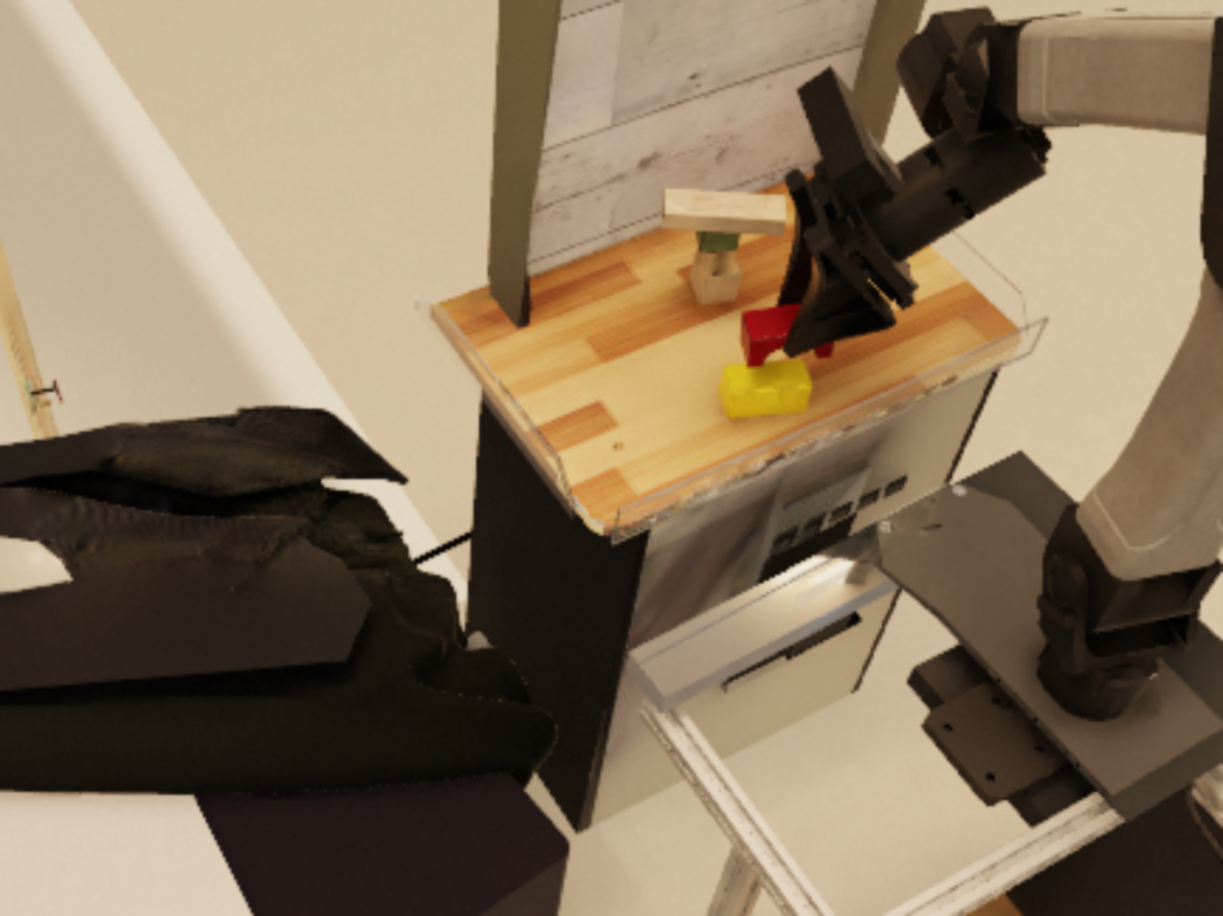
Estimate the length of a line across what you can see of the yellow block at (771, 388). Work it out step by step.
Real size ≈ 6.6 cm
Opposite edges: (719, 392), (811, 385)
Apparent size = √((811 - 719)² + (392 - 385)²) = 92 px
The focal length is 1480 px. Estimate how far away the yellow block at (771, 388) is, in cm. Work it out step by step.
Depth = focal length · real size / apparent size = 1480 · 6.6 / 92 = 106.2 cm
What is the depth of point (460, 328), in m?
1.15
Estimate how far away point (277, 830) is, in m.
0.95
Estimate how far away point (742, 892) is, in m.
0.94
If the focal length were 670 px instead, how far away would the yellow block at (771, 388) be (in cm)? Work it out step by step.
Depth = focal length · real size / apparent size = 670 · 6.6 / 92 = 48.1 cm
